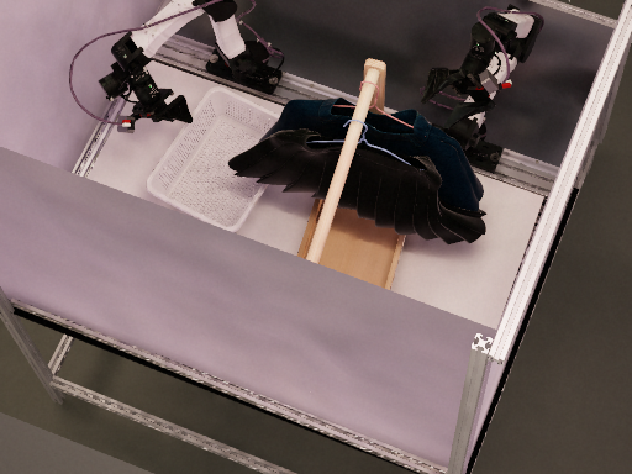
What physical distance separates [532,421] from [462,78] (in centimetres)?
134.5

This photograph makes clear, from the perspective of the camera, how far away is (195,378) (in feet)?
11.631

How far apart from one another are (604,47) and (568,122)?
250 mm

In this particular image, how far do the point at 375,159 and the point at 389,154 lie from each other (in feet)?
0.176

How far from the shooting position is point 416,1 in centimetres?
394.2

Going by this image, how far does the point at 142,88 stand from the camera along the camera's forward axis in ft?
11.656

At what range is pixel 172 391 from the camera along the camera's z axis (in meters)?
4.331

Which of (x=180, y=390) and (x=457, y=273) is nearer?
(x=457, y=273)

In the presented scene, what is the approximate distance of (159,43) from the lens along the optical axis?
3480 millimetres

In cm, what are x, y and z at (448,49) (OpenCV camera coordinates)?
(35.1, -49.5, 387.8)

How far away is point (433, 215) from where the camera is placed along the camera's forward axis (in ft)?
11.054

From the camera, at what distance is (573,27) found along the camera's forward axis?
389.4cm

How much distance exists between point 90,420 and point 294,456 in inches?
24.02

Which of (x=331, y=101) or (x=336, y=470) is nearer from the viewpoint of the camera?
(x=331, y=101)

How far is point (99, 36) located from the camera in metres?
3.499

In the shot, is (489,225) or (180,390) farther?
(180,390)

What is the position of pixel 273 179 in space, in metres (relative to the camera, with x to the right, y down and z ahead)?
(-0.102, -0.137, 3.502)

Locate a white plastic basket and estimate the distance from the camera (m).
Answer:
[219,205], 3.708 m
